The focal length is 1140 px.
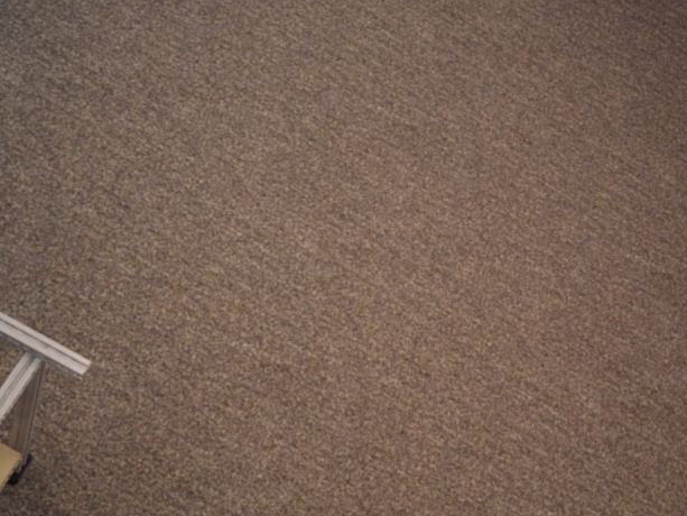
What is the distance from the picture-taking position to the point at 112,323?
1877 mm

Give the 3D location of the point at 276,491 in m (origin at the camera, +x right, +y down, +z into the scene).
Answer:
(-0.107, 0.374, 1.826)

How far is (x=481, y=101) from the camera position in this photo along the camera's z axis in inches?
92.36

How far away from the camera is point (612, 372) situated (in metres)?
2.128

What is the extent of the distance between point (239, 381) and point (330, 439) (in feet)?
0.585

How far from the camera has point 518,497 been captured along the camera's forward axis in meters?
1.949

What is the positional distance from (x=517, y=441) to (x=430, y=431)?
16.3 cm

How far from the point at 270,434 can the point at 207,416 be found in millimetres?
107

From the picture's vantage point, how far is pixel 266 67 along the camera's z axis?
2.217 m

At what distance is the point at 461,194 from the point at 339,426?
0.562 meters

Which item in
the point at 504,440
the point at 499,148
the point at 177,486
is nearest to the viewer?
the point at 177,486

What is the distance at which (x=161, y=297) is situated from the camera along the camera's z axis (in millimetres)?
1924

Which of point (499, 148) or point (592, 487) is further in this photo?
point (499, 148)

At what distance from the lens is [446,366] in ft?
6.651

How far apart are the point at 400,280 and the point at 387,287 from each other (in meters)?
0.032

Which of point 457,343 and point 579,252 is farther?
point 579,252

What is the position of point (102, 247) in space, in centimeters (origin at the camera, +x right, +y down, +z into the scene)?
(-40.5, -1.8, 193.5)

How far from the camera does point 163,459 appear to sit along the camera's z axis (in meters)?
1.796

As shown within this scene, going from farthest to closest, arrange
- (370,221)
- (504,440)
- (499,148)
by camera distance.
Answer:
(499,148)
(370,221)
(504,440)

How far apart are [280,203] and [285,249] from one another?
0.095 m

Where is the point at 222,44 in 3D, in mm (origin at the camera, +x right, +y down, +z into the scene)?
(-233, -412, 2212)

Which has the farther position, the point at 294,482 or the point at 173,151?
the point at 173,151

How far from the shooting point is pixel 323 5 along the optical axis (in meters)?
2.337
